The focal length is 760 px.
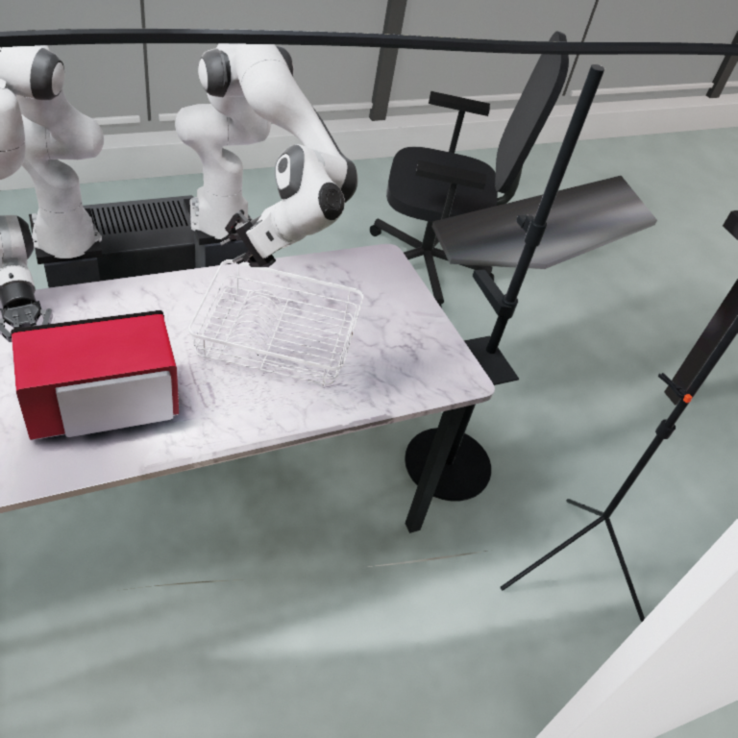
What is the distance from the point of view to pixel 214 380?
189.2 centimetres

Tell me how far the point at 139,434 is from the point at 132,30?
3.601 ft

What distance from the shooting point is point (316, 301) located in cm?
215.0

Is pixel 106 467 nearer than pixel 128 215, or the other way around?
pixel 106 467

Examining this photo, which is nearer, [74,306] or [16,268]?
[16,268]

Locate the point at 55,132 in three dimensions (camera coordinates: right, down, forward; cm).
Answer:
(-75.0, -56.6, 181.2)

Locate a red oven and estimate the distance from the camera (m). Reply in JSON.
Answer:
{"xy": [110, 376], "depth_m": 1.609}

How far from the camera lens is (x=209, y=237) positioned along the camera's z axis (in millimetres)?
2239

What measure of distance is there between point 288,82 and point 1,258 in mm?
810

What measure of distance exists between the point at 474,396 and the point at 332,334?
0.42m

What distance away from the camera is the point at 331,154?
1595mm

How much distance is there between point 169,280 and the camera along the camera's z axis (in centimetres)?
211.8

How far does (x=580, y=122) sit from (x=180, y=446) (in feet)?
3.92

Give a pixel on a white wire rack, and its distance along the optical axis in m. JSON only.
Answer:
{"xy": [352, 289], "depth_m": 2.047}

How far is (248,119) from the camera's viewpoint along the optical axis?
1.99 m

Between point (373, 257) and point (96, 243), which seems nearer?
point (96, 243)

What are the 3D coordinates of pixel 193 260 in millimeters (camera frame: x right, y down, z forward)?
(-563, -347, 2434)

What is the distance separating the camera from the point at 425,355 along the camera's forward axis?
6.779ft

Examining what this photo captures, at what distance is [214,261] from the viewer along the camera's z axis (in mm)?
2300
